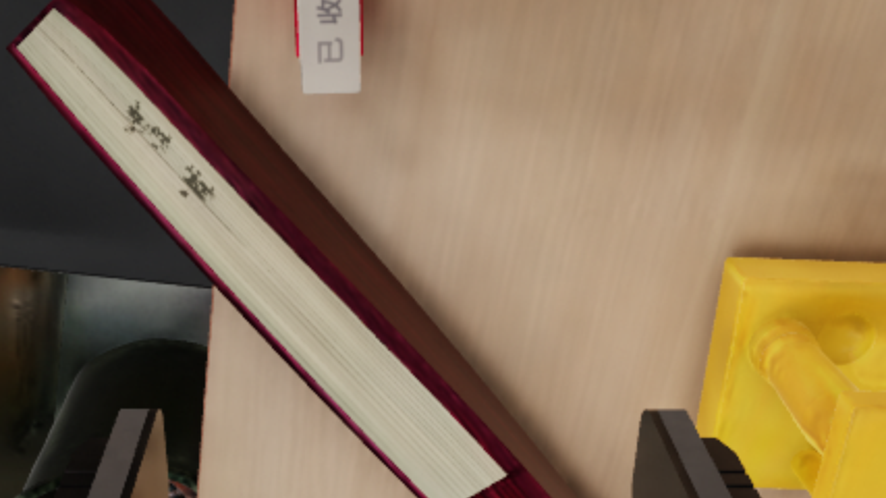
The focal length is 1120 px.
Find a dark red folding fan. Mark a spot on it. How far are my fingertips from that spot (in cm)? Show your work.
Where the fingertips would meet: pixel (399, 435), depth ≈ 20.8 cm
Dark red folding fan: pixel (200, 146), depth ≈ 29.1 cm
Forward = object depth - fingertip depth = 29.1 - 20.8 = 8.3 cm
Right of the fingertips ≈ -4.9 cm
Down from the fingertips ≈ -6.8 cm
Distance = sqrt(forward^2 + right^2 + down^2) = sqrt(8.3^2 + (-4.9)^2 + (-6.8)^2) = 11.8 cm
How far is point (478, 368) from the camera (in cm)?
35.5
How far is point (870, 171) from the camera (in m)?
0.33
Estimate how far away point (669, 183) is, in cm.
32.9
